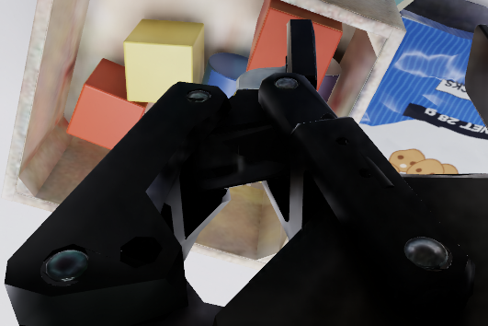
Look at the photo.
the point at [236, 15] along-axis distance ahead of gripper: 9.7 centimetres
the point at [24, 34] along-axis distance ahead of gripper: 15.0 centimetres
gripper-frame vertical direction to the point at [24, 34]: down
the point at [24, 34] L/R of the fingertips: left
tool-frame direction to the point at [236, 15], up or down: down
